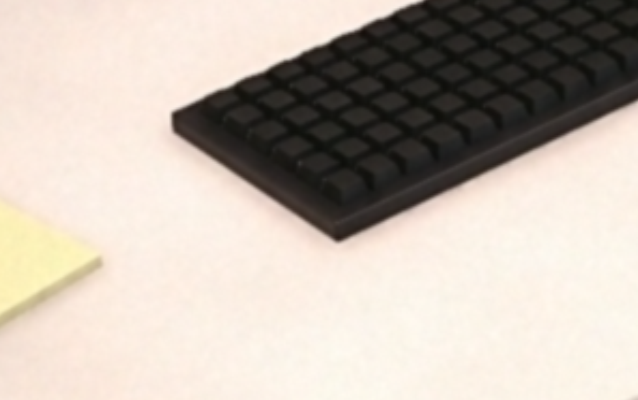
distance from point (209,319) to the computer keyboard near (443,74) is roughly 0.7 feet
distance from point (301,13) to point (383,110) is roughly 0.4 feet
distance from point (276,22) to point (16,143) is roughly 0.5 feet
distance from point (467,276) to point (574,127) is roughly 0.4 feet
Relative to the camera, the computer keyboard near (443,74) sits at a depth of 6.9 feet.
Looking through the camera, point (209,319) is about 6.4 feet away.
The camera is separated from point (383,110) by 6.8 feet.
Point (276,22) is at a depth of 7.1 feet.
